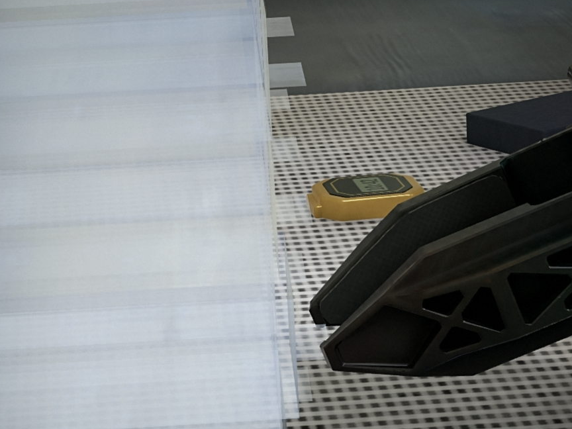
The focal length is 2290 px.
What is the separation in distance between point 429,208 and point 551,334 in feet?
0.151

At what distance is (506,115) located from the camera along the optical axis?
0.854m

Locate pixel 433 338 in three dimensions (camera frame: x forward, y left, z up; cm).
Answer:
(48.1, -3.1, -2.6)

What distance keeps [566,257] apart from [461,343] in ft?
0.093

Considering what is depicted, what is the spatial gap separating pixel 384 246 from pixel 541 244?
0.164ft

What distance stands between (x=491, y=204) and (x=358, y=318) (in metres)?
0.050

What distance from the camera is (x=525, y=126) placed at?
0.835 metres

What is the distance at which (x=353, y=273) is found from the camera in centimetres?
51.6

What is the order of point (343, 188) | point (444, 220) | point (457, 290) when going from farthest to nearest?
point (343, 188), point (444, 220), point (457, 290)

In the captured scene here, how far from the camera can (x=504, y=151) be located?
0.846 meters

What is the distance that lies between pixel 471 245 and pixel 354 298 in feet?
0.153

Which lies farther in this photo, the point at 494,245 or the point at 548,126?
the point at 548,126

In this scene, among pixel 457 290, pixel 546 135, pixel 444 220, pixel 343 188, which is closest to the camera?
pixel 457 290

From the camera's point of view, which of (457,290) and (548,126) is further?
(548,126)

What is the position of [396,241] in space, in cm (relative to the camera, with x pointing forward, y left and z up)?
(51.5, -2.5, -0.6)

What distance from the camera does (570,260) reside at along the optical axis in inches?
18.84

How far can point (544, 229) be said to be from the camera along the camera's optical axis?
18.85 inches

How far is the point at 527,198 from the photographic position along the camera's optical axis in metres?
0.520

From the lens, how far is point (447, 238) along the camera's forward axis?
484 mm

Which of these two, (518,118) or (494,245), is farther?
(518,118)

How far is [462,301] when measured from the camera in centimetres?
47.6

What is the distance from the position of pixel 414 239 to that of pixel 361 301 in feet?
0.061

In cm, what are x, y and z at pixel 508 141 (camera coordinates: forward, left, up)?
(84.3, -8.2, 2.7)
